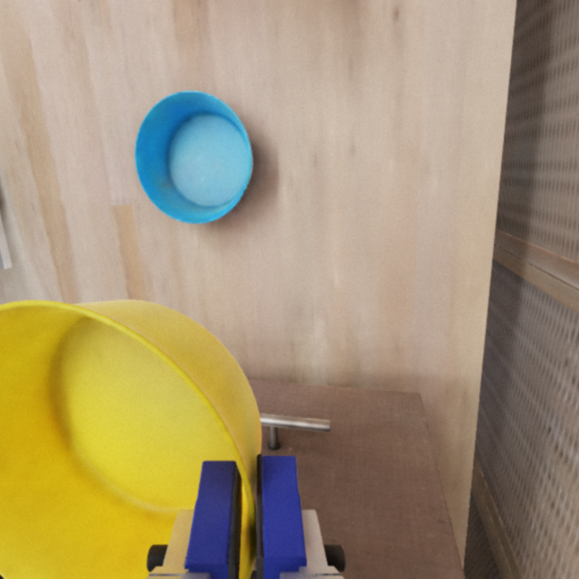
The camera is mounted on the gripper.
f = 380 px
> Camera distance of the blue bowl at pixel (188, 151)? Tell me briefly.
From the viewpoint of this photo, the blue bowl at pixel (188, 151) is 0.396 meters away.
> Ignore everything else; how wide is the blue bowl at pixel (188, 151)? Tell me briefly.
The breadth of the blue bowl at pixel (188, 151) is about 0.116 meters.
